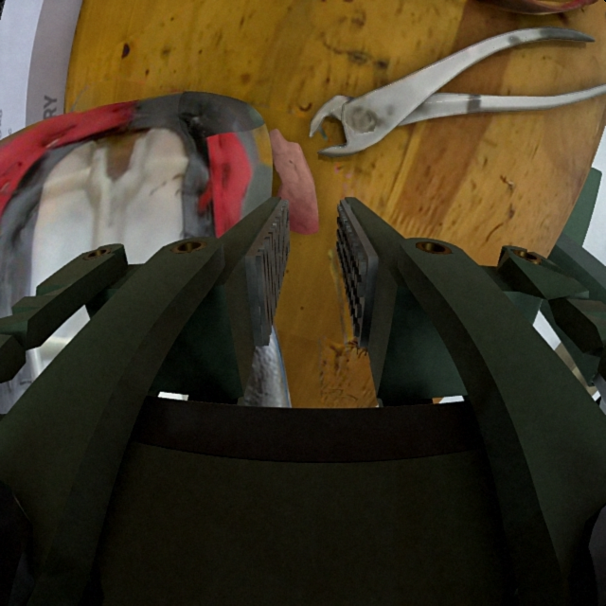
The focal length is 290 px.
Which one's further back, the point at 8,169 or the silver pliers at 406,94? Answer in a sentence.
Of the point at 8,169 and the silver pliers at 406,94, the one sitting further away is the silver pliers at 406,94.
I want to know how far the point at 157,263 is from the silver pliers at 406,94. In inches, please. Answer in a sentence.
In the real scene, the point at 157,263 and the silver pliers at 406,94 are separated by 5.2 in, point to point.
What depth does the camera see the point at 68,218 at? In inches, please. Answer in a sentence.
The range from the camera to the point at 68,218 is 4.0 in.
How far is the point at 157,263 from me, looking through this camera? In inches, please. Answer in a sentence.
The distance from the camera to the point at 157,263 comes out to 1.5 in.
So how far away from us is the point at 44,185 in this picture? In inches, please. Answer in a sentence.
From where the picture was taken, the point at 44,185 is about 3.3 in away.
